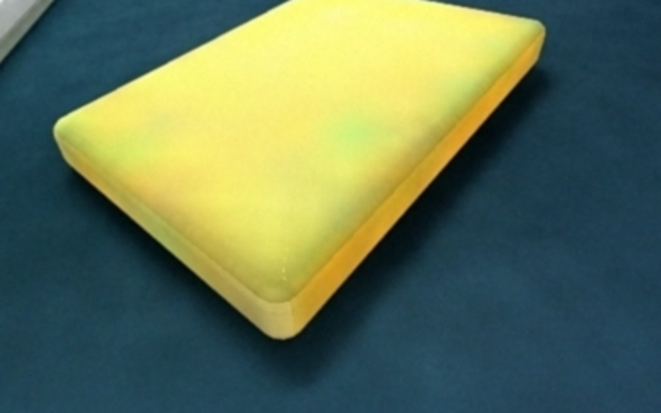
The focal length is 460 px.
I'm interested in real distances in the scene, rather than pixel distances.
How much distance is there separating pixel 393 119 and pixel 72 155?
6.7 centimetres

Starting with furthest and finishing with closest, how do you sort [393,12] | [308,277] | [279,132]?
[393,12], [279,132], [308,277]

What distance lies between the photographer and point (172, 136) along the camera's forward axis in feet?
0.29

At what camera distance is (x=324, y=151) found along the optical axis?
0.08 metres

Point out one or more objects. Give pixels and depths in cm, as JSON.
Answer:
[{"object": "yellow sponge block", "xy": [271, 103], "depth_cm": 9.6}]

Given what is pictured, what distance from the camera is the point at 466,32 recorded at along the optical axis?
0.386 feet

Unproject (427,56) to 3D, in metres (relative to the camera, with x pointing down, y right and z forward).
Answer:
(-0.035, 0.022, 0.109)

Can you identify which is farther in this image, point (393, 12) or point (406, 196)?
point (393, 12)

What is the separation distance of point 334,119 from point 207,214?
0.110 feet

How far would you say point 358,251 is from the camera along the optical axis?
0.248 ft

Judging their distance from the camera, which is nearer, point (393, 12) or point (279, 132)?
point (279, 132)

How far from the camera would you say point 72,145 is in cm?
8.8

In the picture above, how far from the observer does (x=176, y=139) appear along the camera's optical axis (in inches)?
3.41

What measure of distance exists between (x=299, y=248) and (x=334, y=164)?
20 millimetres

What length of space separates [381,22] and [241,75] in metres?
0.04

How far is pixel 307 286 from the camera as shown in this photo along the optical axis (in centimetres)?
6.6

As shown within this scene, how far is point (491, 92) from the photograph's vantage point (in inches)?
4.03

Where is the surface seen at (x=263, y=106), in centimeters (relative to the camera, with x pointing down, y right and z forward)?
(-2.1, -1.4, 9.5)
